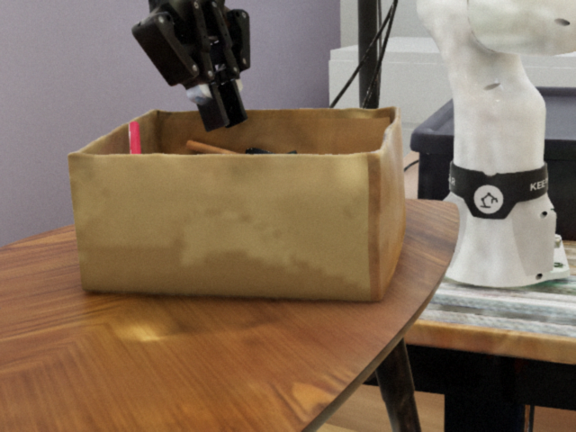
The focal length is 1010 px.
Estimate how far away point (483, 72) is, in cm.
122.3
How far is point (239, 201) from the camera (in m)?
0.72
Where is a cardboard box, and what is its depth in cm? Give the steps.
Position in the image: (316, 248)
Edge pixels: (72, 207), (404, 203)
Apparent size = √((404 − 72)² + (207 − 203)²) = 332 px
Real size ≈ 24.4 cm
Distance = focal length × real size ÷ apparent size = 1010 × 24.4 ÷ 332 = 74.2 cm
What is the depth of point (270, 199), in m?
0.71
